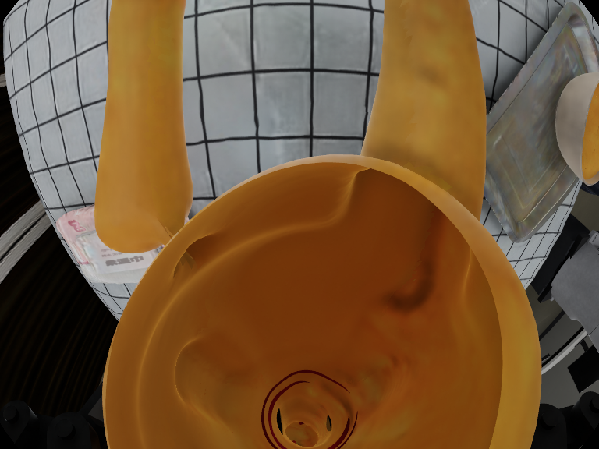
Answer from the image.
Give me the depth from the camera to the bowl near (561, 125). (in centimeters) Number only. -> 11.8
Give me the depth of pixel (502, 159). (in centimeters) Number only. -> 16.7
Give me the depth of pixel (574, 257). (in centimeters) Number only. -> 24.8
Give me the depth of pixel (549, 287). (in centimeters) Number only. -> 30.3
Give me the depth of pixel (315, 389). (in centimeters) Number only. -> 10.2
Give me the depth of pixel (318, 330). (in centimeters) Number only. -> 8.3
